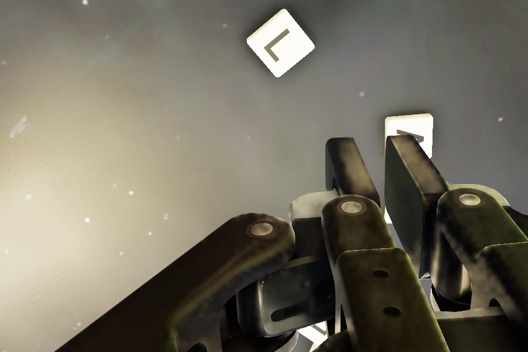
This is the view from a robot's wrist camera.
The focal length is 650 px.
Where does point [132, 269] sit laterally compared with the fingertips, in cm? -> left: 8.2
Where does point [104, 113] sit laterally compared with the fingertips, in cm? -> left: 8.6
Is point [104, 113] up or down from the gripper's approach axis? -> down
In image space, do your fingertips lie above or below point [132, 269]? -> above
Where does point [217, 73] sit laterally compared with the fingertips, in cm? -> left: 4.2
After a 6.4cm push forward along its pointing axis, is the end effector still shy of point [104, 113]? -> yes
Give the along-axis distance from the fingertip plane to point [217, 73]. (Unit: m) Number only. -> 0.084
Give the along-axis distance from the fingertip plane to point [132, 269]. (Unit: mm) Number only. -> 82
